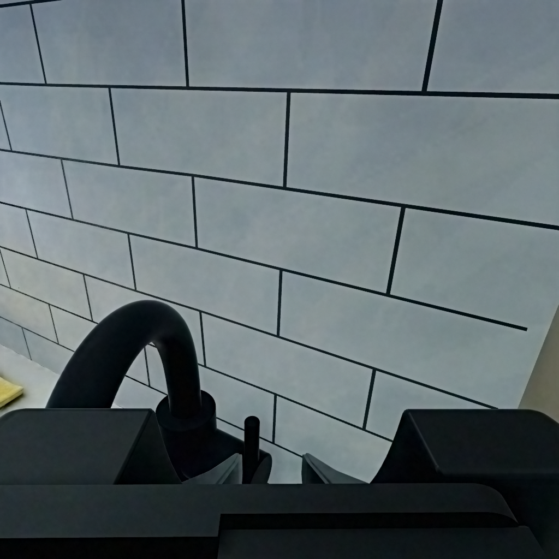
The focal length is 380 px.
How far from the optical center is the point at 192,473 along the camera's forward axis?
0.197 metres

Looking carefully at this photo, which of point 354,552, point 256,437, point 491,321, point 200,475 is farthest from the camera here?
point 256,437

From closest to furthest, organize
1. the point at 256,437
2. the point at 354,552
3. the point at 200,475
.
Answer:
the point at 354,552 < the point at 200,475 < the point at 256,437

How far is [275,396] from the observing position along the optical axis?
20.6 cm

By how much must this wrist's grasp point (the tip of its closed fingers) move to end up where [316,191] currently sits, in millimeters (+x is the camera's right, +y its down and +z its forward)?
(18, -108, 4)

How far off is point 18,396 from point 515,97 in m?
0.364

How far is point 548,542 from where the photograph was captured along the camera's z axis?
0.045 m

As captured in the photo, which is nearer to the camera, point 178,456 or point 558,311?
point 558,311

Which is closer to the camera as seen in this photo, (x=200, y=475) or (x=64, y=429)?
(x=64, y=429)

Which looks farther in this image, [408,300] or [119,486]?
[408,300]

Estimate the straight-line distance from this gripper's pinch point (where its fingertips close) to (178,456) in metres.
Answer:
0.072

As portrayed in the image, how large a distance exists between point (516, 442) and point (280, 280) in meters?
0.137

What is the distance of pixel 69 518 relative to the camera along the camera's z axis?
0.034 m

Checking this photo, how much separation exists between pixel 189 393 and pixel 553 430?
170 millimetres

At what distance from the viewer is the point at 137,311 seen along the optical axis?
0.432 feet

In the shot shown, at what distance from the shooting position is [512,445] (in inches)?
1.72

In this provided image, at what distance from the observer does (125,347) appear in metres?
0.119

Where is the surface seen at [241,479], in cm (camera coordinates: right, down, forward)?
(-1.5, 7.7, 14.5)

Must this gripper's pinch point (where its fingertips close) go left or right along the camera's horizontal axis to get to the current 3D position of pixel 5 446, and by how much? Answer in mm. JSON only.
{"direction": "left", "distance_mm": 28}

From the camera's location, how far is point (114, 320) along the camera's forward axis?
123 mm

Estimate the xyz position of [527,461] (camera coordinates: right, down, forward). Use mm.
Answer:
(27, 20, 42)

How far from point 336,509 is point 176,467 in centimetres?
19.3

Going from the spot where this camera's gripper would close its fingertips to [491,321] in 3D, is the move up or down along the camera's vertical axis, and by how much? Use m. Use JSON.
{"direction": "up", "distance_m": 0.057}

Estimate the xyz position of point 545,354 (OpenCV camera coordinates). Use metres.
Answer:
(0.090, 0.025, 0.127)

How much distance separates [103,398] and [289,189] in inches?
4.07

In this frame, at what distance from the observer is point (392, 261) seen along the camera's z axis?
0.487 feet
